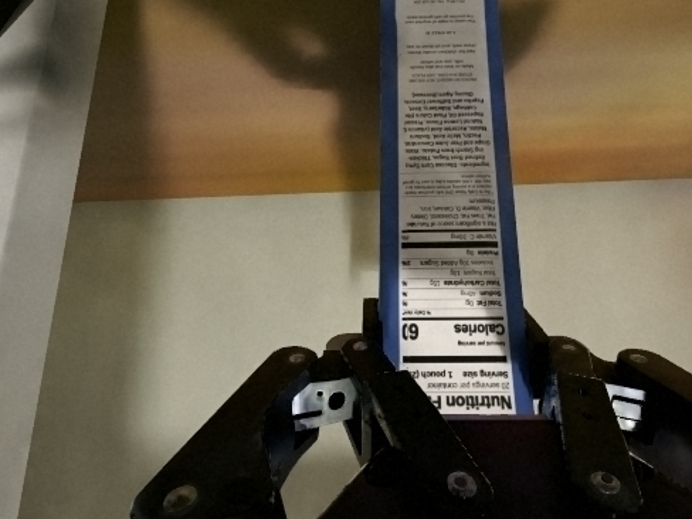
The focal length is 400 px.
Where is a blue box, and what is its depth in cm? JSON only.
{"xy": [433, 213], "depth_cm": 15.0}
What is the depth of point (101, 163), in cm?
35.6
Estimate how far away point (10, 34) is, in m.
0.113
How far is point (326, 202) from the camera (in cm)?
43.5
